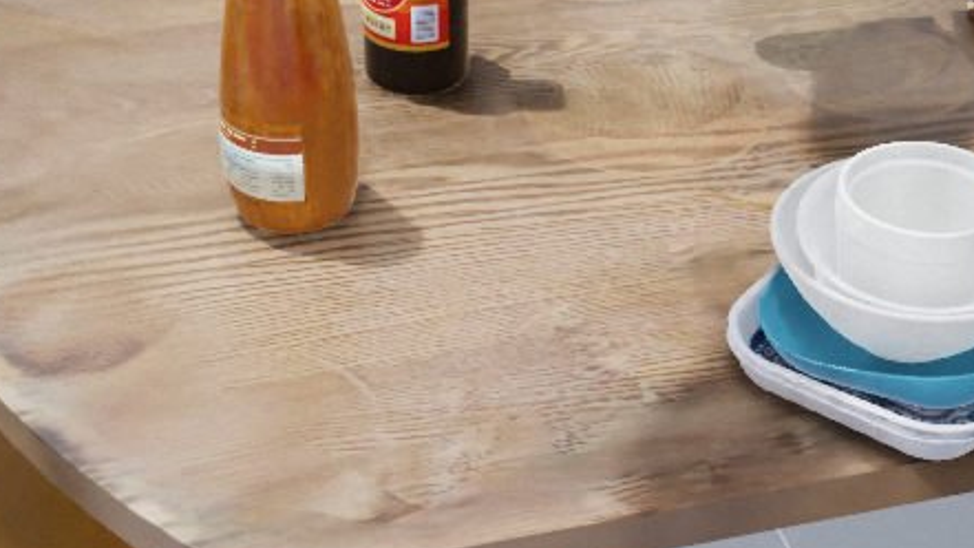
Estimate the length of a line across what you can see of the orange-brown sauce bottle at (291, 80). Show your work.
Physical span: about 7.2 cm
Endpoints: (219, 80), (355, 80)
Span in pixels = 355 - 219 = 136 px
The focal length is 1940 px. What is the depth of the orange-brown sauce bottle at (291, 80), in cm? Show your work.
Depth = focal length * physical span / span in pixels = 1940 * 7.2 / 136 = 102.7 cm
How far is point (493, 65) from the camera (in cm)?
121.6
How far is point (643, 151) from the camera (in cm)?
114.1
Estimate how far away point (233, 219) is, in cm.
108.2
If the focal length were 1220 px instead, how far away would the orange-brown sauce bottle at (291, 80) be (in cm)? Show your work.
Depth = focal length * physical span / span in pixels = 1220 * 7.2 / 136 = 64.6 cm
